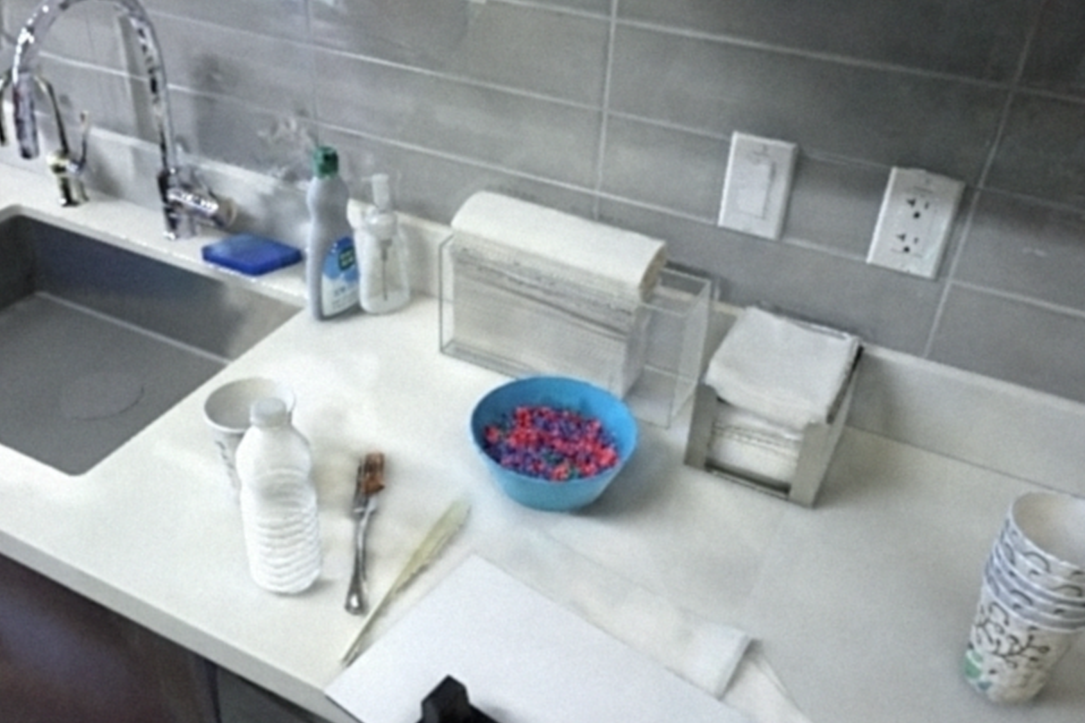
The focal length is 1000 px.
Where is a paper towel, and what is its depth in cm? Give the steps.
Location: (652, 625)
Opposite edges: (513, 547), (734, 667)
Apparent span = sqrt((734 - 513)^2 + (667 - 547)^2) = 251 px
Physical span ≈ 23.5 cm
Distance from the camera = focal length * physical span / apparent span = 1000 * 23.5 / 251 = 93.6 cm
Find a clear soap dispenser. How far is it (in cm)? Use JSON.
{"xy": [380, 280], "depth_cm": 129.8}
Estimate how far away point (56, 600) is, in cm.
102.5
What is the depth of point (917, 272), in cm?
105.4
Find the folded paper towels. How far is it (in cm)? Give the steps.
Location: (518, 215)
Opposite edges: (460, 209), (651, 263)
Apparent span = sqrt((651 - 460)^2 + (263 - 209)^2) = 198 px
Physical span ≈ 23.6 cm
Distance from the camera = focal length * physical span / apparent span = 1000 * 23.6 / 198 = 119.2 cm
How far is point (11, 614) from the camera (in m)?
1.097
